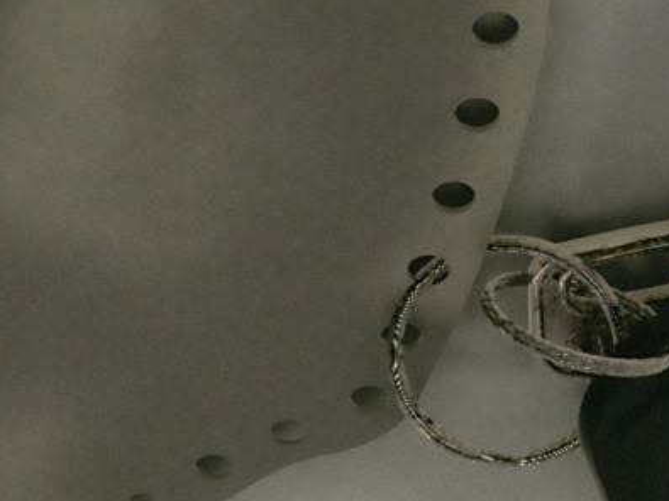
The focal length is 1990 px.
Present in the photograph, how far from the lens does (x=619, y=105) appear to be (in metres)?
0.18

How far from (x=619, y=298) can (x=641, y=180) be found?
0.01m

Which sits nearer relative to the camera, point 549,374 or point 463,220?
point 463,220

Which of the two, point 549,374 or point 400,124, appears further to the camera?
point 549,374

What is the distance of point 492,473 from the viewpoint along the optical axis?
0.22m

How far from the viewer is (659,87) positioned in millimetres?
178

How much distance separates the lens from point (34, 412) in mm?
203

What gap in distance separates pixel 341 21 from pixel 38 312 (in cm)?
4.6

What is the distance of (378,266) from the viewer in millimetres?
187

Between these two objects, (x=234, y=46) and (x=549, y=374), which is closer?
(x=234, y=46)

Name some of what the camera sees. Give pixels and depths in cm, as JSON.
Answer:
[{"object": "large silver keyring plate", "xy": [268, 171], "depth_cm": 17.9}]

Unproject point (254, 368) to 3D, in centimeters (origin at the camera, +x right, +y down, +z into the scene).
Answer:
(-0.8, 1.2, 19.7)

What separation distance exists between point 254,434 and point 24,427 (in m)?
0.02

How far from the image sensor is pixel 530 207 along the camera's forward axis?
0.619 ft

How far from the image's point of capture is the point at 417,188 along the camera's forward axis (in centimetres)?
18.0

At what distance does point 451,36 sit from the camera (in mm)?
168

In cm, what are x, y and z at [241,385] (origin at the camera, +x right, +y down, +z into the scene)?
(-0.9, 1.3, 19.9)

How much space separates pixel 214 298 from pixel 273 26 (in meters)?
0.03
